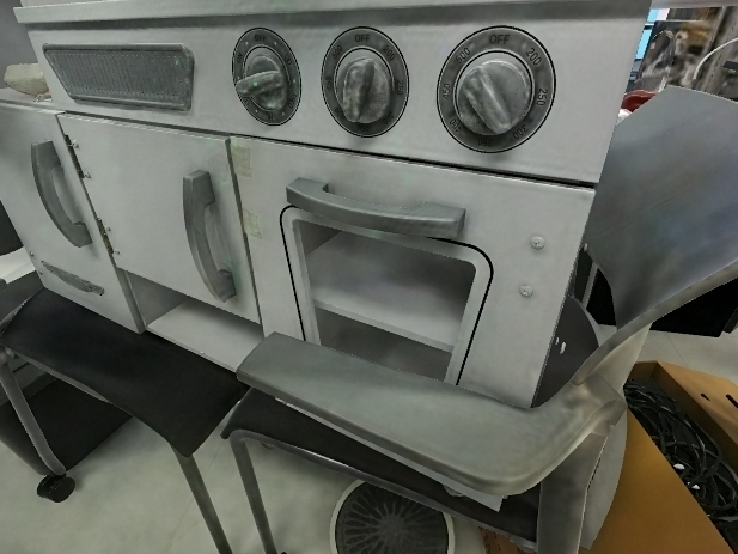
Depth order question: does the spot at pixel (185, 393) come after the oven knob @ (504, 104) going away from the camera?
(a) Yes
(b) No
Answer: a
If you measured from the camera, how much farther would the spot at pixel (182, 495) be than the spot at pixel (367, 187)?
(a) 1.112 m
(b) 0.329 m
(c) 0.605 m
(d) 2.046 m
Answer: c
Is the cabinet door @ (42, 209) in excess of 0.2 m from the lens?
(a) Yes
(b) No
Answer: a
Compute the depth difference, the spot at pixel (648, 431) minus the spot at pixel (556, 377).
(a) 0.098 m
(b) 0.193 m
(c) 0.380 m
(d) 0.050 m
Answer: a
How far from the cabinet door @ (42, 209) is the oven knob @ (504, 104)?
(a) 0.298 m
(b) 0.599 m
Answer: b
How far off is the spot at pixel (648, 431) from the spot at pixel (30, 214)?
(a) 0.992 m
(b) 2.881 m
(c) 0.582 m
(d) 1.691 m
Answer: a
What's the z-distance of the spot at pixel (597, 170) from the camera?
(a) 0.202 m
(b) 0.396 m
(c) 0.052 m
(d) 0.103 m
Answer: a
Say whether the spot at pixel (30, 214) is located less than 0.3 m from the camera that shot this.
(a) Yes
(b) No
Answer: b
